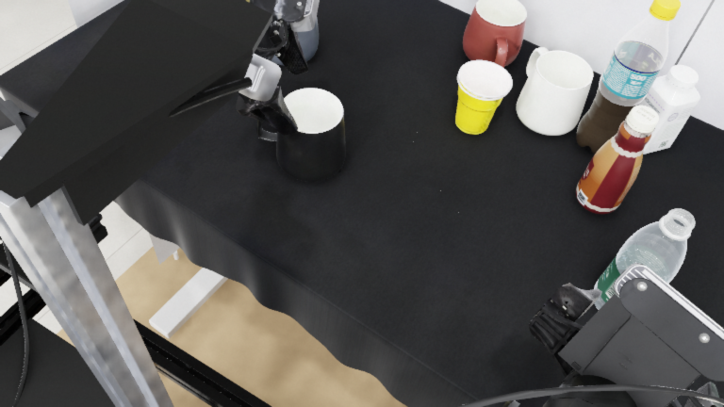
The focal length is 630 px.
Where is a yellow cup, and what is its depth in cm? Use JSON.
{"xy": [469, 122], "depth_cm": 90.5}
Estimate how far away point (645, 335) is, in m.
0.39
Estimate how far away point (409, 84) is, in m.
0.98
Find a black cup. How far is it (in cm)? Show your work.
Pixel: (311, 117)
Opposite edges: (277, 159), (343, 111)
Apparent size = √((343 - 277)² + (159 - 111)²) = 82 px
Actual size ≈ 10.9 cm
Depth = focal length × actual size / apparent size = 630 × 10.9 / 82 = 83.7 cm
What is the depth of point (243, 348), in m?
1.49
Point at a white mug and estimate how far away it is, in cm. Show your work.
Pixel: (547, 107)
Opposite edges: (541, 133), (565, 52)
Apparent size = √((565 - 541)² + (133 - 52)²) = 84 px
Actual size ≈ 12.2 cm
Depth = focal length × actual size / apparent size = 630 × 12.2 / 84 = 91.5 cm
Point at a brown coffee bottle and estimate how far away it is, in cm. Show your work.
Pixel: (597, 181)
Opposite edges: (600, 147), (638, 170)
Apparent size = √((638 - 600)² + (170 - 147)²) = 44 px
Actual size ≈ 5.4 cm
Depth = focal length × actual size / apparent size = 630 × 5.4 / 44 = 77.3 cm
